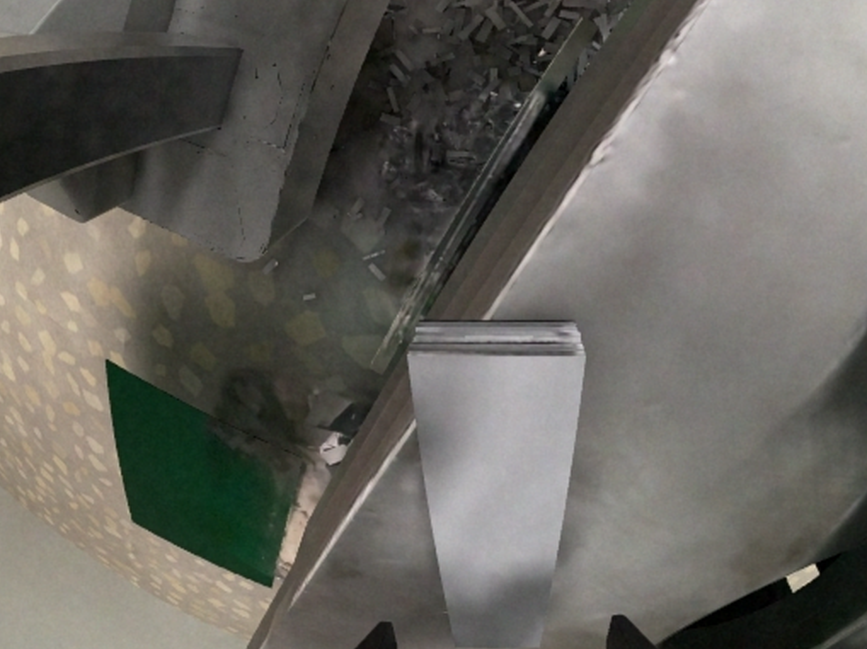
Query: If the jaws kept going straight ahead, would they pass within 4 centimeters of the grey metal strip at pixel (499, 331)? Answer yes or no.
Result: no
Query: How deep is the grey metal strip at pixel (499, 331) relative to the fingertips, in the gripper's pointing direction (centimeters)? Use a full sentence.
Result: The forward distance from the fingertips along the tool axis to the grey metal strip at pixel (499, 331) is 1.8 centimeters.
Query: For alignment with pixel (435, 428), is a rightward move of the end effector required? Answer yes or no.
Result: no
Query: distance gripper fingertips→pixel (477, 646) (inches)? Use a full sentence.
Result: Right now, pixel (477, 646) is 3.2 inches from the gripper tips.
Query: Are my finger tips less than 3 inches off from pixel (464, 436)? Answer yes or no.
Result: yes
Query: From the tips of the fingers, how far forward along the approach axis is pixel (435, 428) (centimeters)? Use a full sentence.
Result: The gripper's remaining advance to be level with pixel (435, 428) is 1.1 centimeters.
